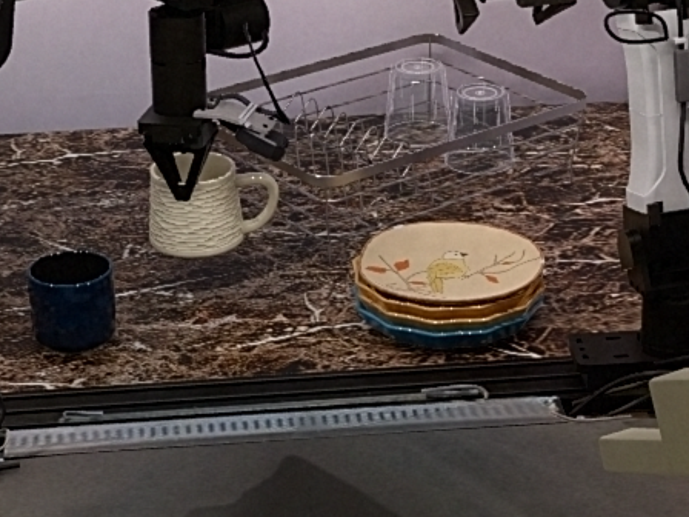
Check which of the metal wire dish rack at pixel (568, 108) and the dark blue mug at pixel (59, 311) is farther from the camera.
The metal wire dish rack

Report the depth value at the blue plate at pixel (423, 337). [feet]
Roughly 7.1 feet

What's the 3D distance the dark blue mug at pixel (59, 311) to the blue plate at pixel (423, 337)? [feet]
Roughly 1.2 feet

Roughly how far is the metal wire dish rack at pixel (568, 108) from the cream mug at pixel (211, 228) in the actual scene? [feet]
Roughly 1.6 feet

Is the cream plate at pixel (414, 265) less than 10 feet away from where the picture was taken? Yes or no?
Yes

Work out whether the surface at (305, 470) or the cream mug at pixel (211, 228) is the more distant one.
The cream mug at pixel (211, 228)

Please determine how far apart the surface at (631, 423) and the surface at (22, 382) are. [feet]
Roughly 2.0 feet

